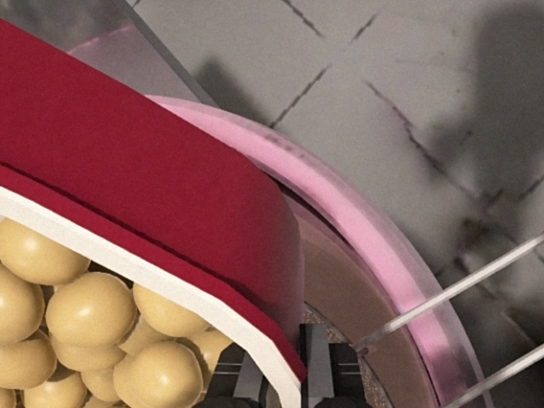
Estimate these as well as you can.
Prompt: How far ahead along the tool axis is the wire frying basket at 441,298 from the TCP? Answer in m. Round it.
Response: 0.07 m

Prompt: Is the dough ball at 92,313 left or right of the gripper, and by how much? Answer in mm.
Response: Left: 56 mm

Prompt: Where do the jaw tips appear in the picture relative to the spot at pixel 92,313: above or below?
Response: Below

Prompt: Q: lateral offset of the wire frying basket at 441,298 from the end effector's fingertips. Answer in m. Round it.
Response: Right: 0.05 m

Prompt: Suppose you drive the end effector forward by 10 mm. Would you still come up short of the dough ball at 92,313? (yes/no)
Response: Yes

